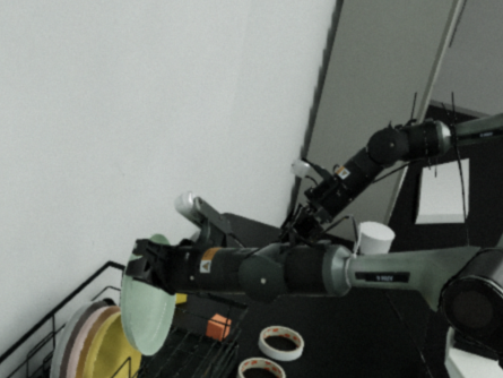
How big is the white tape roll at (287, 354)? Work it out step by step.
Real span ≈ 9.0 cm
Edge pixels: (258, 339), (302, 347)
Span in the image = √((302 − 258)² + (347 − 339)²) = 45 px
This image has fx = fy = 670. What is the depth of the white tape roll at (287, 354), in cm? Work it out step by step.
Distance = focal length × real span / span in the image = 670 × 9.0 / 45 = 134.0 cm
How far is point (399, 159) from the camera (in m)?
1.12
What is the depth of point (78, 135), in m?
1.05
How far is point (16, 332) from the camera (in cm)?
105.8
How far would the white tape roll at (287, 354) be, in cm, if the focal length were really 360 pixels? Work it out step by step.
Distance = focal length × real span / span in the image = 360 × 9.0 / 45 = 72.0 cm
